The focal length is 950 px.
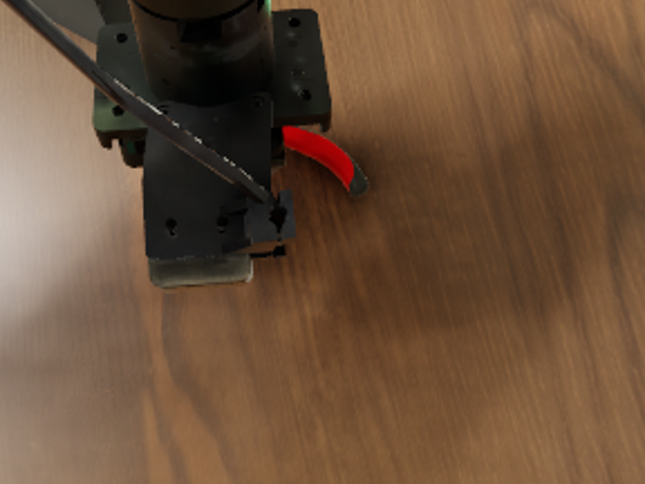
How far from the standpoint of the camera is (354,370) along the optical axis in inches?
18.60

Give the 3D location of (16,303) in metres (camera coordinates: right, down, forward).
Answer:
(-0.160, 0.032, 0.486)

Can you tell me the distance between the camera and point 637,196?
501mm

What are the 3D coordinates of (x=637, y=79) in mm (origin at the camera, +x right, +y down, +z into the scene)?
(170, -89, 524)

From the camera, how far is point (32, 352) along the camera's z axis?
477mm

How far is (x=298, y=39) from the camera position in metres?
0.42

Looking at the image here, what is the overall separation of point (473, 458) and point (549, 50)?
8.93 inches

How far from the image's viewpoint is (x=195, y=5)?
344mm

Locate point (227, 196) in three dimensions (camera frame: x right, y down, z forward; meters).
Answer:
(-0.038, -0.018, 0.377)

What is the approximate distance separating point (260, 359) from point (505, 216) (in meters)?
0.15

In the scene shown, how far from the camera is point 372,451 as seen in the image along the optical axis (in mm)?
459

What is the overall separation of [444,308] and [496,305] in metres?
0.03

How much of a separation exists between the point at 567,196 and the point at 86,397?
0.27m

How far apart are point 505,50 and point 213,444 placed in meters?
0.27

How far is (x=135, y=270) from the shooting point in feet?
1.61

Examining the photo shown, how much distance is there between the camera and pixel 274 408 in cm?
46.7

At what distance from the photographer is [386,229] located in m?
0.50
